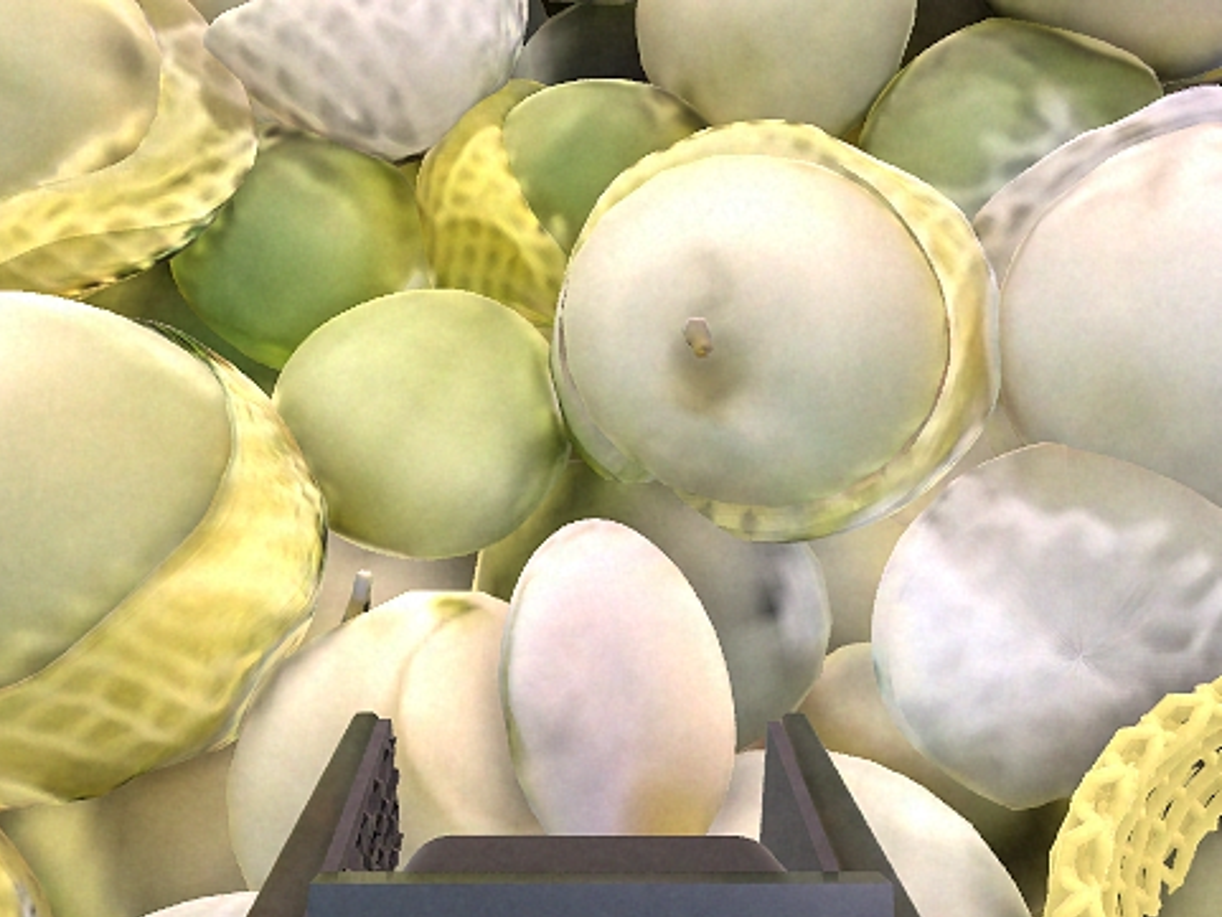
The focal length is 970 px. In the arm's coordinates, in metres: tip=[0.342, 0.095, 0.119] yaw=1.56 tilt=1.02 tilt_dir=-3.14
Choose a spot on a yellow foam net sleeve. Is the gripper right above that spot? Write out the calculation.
Yellow foam net sleeve: pixel (1106, 809)
Going straight down, the gripper lands at: (583, 865)
Offset right in the picture ≈ 0.094 m
Offset up in the picture ≈ 0.005 m
Picture right, in the arm's axes = (cos(yaw), sin(yaw)) = (cos(1.56), sin(1.56)) = (0.011, 1.000)
Picture up, in the arm's axes = (-sin(yaw), cos(yaw)) = (-1.000, 0.011)
Move = offset right × picture right + offset up × picture up = 0.094 × (0.011, 1.000) + 0.005 × (-1.000, 0.011) = (-0.004, 0.094) m
Target = tip + move = (0.342, 0.095) + (-0.004, 0.094) = (0.338, 0.189) m
Length of the move = √((-0.004)² + 0.094²) = 0.094 m
Lined up (within 0.02 m)? 0.094 ≥ 0.02, so no
